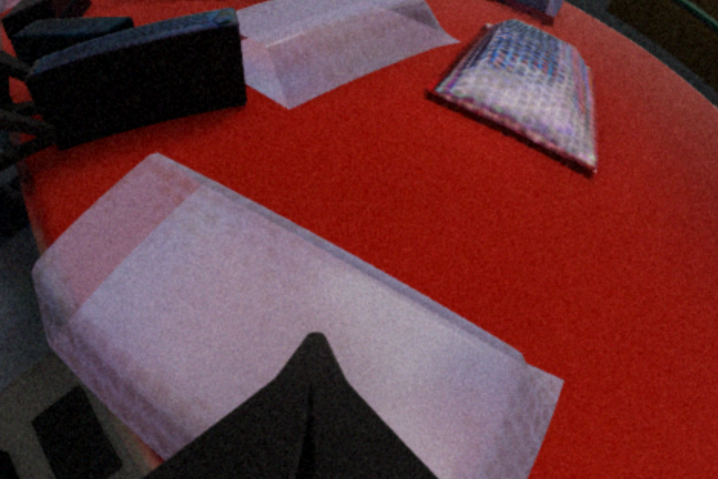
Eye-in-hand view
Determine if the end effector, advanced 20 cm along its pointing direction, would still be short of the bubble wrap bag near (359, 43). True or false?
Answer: True
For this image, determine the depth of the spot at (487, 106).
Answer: ~27.3 cm
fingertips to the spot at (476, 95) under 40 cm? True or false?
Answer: True
